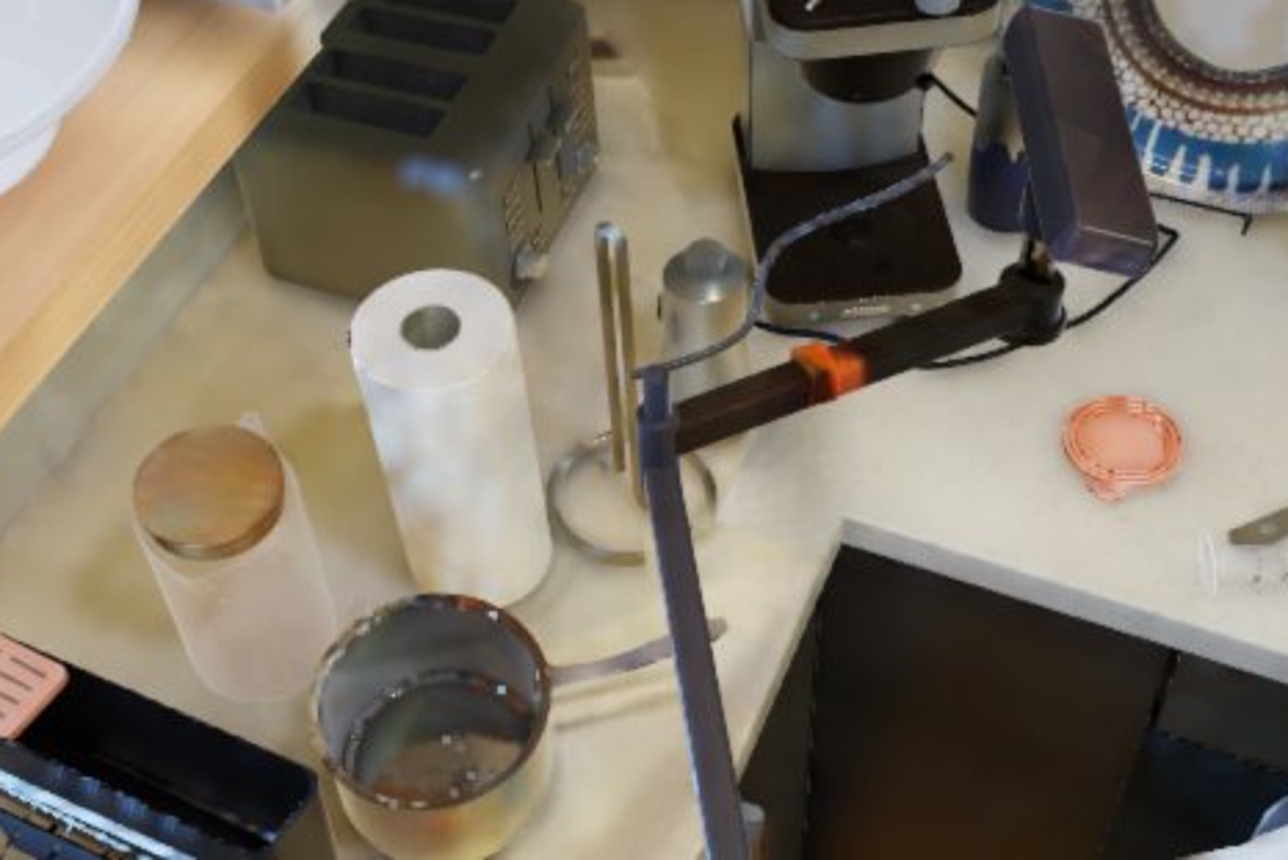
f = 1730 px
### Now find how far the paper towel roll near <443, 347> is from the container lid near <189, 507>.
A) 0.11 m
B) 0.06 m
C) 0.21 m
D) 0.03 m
C) 0.21 m

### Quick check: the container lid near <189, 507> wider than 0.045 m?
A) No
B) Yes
B) Yes

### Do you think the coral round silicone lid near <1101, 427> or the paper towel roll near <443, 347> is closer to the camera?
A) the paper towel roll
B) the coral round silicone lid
A) the paper towel roll

